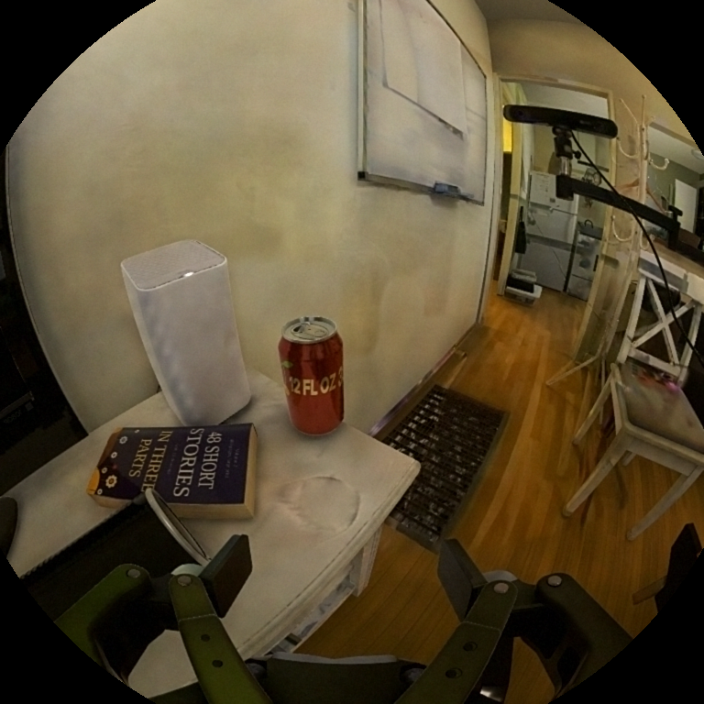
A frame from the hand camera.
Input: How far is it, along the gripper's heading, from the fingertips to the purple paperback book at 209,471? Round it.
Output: ~11 cm
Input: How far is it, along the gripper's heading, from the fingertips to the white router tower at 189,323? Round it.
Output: ~11 cm
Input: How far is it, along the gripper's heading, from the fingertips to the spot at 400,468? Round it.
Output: ~16 cm
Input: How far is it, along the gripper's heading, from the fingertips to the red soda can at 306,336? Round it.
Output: ~13 cm
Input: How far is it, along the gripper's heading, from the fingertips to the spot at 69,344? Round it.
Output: ~13 cm
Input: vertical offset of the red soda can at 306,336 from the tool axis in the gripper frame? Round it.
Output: 12 cm up
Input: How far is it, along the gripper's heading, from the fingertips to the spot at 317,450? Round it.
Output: ~18 cm
